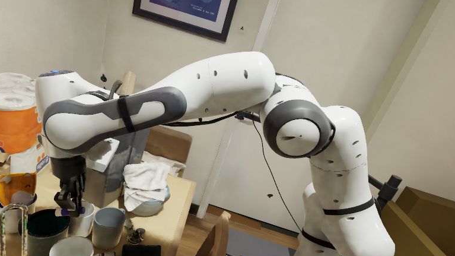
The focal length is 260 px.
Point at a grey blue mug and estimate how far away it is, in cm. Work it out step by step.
Pixel: (112, 229)
Endpoints: (106, 248), (111, 206)
Span in the image = √((111 − 106)² + (248 − 206)²) = 42 px
True span ≈ 11.9 cm
Depth = focal length × true span ÷ span in the image = 260 × 11.9 ÷ 42 = 73.7 cm
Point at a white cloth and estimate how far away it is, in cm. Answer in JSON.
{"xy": [138, 180], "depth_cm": 90.8}
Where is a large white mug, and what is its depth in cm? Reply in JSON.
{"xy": [69, 252], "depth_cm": 62.8}
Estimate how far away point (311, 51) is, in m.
1.853
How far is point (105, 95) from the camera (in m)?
0.526
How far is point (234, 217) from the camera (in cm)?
233.8
